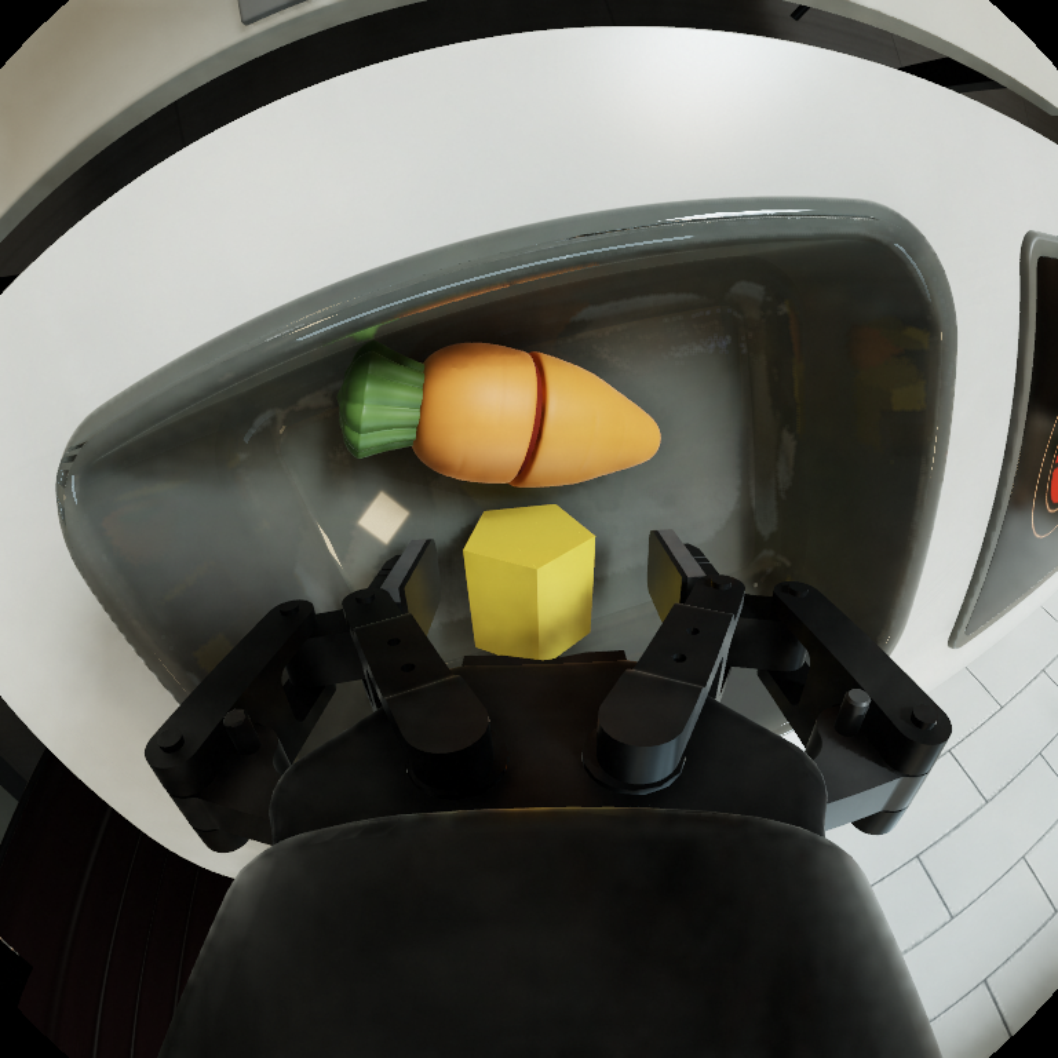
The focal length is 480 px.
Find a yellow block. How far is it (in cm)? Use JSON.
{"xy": [547, 591], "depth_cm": 13.8}
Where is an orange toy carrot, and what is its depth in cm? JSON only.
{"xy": [582, 431], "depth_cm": 11.8}
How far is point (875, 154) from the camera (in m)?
0.068
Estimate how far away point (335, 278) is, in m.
0.072
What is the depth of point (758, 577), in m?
0.195
